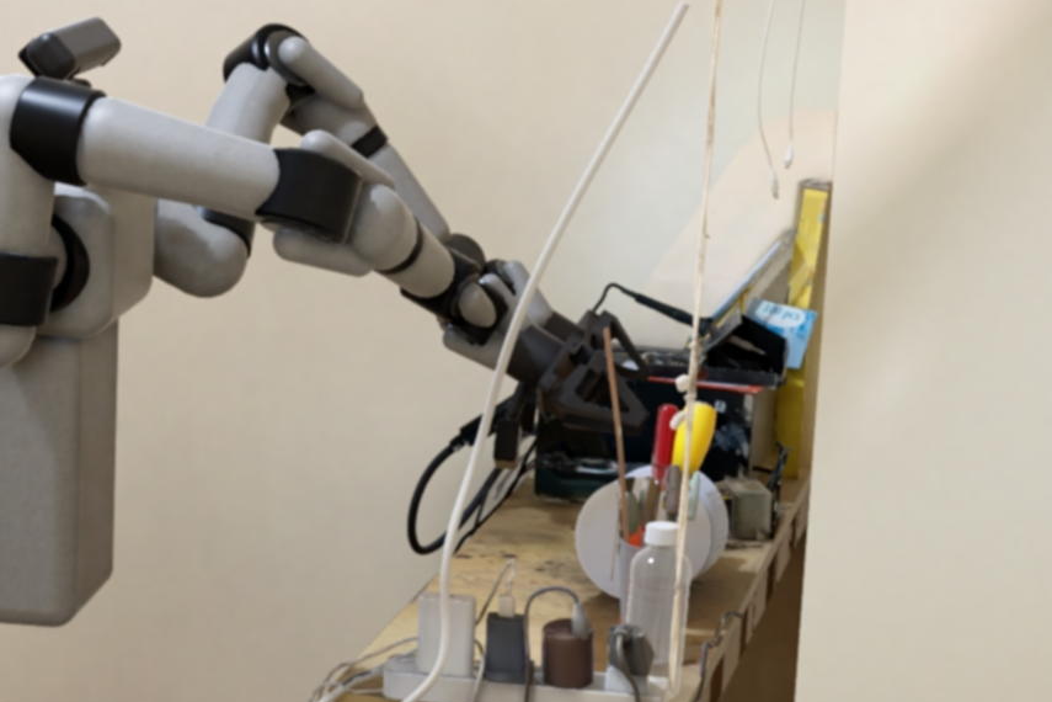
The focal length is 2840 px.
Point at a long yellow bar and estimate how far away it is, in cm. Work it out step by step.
Pixel: (817, 197)
Edge pixels: (797, 307), (818, 179)
Size in pixels = sqrt((818 - 797)**2 + (307 - 179)**2) = 130 px
Actual size ~ 15.6 cm
Depth = focal length * actual size / size in pixels = 2840 * 15.6 / 130 = 340.8 cm
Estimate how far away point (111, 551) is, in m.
2.760
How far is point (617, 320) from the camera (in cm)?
312.5
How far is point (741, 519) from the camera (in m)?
3.167
